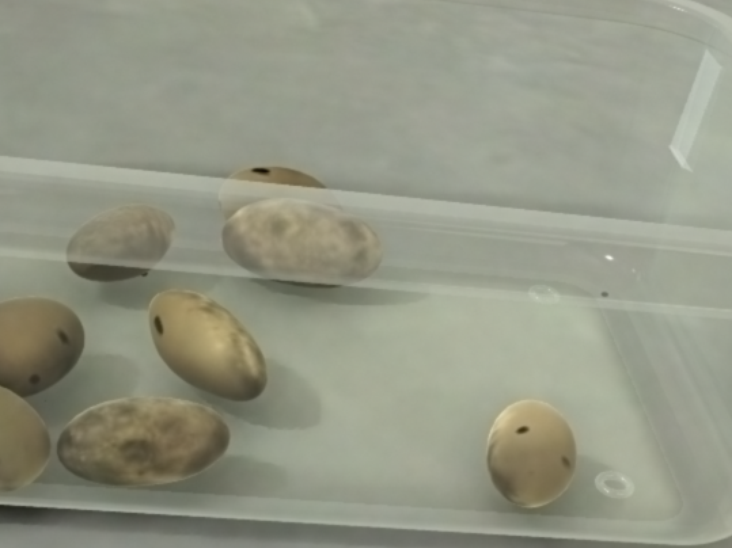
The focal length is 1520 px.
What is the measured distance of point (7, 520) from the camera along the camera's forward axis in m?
0.19

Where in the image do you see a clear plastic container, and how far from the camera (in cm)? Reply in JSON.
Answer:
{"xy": [606, 360], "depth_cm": 18.0}

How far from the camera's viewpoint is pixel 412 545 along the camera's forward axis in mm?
195

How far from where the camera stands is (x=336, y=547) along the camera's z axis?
193 millimetres

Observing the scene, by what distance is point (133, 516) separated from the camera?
0.633 ft
